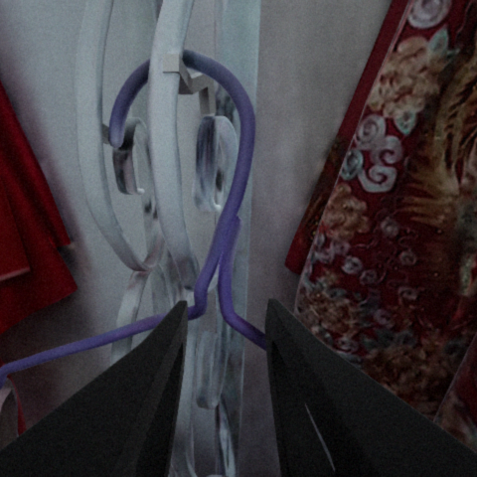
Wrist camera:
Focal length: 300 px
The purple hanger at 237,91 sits 77 mm from the gripper's fingertips.
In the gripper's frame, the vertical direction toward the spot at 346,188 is down.
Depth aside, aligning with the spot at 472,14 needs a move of 176 mm right and 115 mm up.
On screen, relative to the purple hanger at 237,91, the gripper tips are lower.
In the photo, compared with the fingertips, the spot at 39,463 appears lower.
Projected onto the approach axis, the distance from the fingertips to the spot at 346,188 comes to 186 mm.
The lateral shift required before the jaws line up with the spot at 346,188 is 113 mm right.
